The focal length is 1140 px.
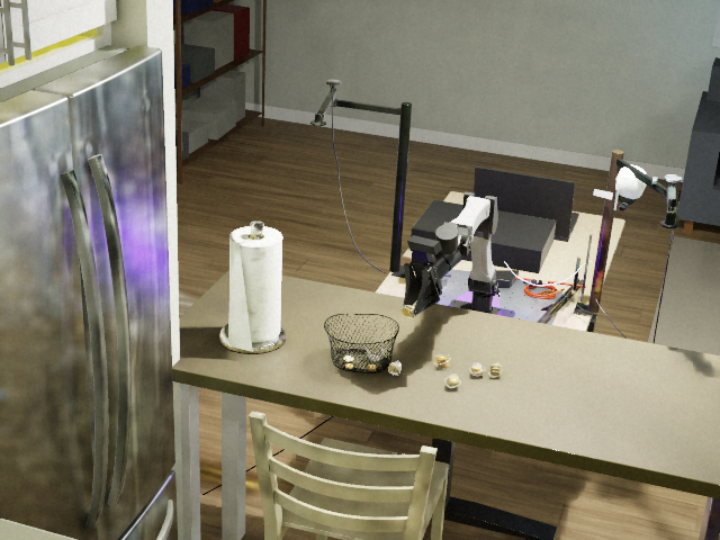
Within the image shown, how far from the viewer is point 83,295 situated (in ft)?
7.70

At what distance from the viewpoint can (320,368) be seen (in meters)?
3.01

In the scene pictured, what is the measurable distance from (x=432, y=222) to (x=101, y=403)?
1904mm

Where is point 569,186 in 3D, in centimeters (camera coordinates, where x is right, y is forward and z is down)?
(73.9, 402.4, -29.5)

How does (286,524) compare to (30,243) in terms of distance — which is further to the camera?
(286,524)

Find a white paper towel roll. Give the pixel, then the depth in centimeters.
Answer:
[246,260], 297.2 centimeters

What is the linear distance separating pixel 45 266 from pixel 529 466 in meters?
2.51

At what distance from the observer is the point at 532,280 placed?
147.17 inches

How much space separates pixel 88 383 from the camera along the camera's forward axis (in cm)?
243.4

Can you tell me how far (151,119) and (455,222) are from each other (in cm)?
91.4

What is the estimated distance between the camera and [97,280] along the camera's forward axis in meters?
2.27

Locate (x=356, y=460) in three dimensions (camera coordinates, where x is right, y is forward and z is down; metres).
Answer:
(-0.009, 2.632, 0.439)

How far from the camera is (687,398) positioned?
2959mm

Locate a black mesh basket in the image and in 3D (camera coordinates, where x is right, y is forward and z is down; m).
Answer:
[385,366], at (0.067, 3.033, 0.255)

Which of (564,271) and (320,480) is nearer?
(320,480)

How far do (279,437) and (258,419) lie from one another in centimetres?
6.8

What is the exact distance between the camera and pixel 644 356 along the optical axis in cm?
315.7

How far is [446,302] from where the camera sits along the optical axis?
3.64m

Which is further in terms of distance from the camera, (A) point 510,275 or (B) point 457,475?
(B) point 457,475

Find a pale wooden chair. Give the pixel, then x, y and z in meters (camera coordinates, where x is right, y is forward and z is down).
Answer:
[392,506], at (0.083, 2.968, 0.615)
